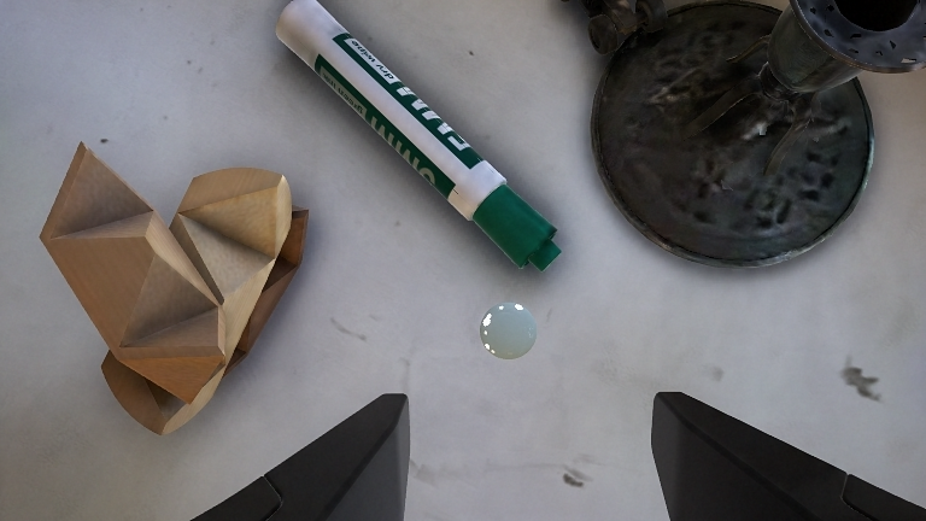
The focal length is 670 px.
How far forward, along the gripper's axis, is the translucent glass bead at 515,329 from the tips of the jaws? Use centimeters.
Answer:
It's 9.7 centimeters.
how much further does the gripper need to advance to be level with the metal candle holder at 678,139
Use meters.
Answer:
It's 0.117 meters.
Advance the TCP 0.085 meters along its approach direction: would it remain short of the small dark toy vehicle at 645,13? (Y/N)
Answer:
Y.
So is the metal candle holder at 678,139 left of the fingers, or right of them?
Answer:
Right, judging by the image.
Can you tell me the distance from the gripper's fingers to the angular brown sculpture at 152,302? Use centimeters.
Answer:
9.8 centimeters away.
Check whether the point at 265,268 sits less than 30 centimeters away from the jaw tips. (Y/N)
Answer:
Y.
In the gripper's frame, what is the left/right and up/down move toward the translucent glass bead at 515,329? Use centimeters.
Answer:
It's 0.3 centimeters right and 2.2 centimeters down.
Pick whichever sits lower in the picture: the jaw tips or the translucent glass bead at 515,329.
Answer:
In the picture, the jaw tips appear lower than the translucent glass bead at 515,329.
